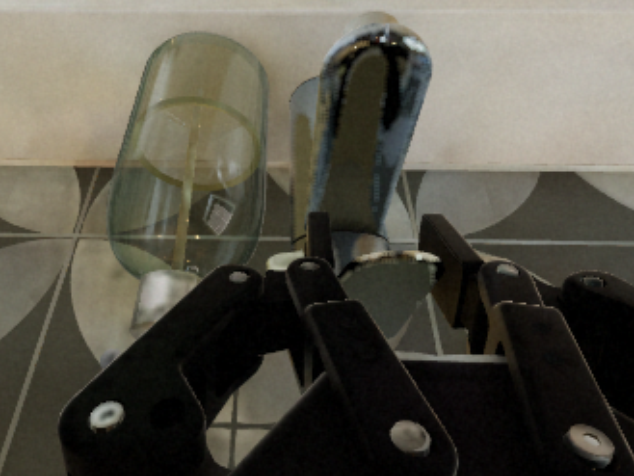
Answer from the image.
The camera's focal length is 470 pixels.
Prompt: is it lined up with the clear glass soap dispenser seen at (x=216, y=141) within 0.03 metres or not
Response: no

Prompt: how much further forward from fingertips to the clear glass soap dispenser
Answer in metres. Leave out the unit.
Response: 0.048

